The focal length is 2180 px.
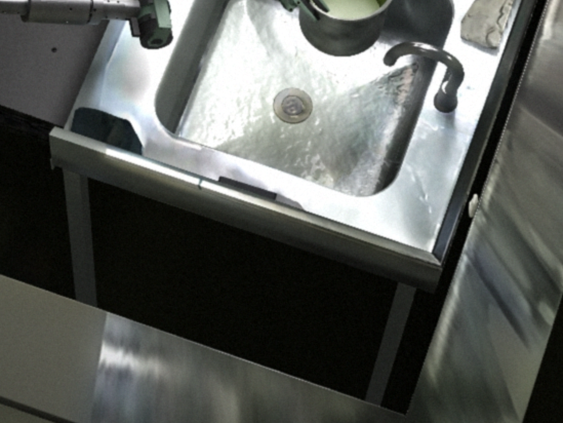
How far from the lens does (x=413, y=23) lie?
4644 millimetres

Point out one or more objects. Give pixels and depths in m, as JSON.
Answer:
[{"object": "silver sink tap spout", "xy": [449, 58], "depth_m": 4.174}]

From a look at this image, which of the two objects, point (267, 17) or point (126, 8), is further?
point (267, 17)

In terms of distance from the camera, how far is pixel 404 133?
460.4 cm

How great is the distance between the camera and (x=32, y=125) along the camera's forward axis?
16.419 feet

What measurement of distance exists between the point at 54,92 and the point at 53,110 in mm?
44

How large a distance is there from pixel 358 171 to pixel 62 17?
30.75 inches

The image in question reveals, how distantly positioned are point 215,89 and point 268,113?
0.122 meters

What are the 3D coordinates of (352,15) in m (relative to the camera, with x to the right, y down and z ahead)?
(0.141, -0.390, 4.364)

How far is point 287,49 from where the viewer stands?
4.692 m

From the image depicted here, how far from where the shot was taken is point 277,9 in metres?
4.715

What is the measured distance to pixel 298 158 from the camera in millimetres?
4597

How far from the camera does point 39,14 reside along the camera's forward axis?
13.526 ft

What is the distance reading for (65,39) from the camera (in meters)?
4.978

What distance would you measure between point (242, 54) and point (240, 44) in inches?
0.95

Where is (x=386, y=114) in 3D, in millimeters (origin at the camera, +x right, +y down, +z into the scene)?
(222, -206, 4639)

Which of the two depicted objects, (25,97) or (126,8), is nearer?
(126,8)

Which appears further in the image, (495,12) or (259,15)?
(259,15)
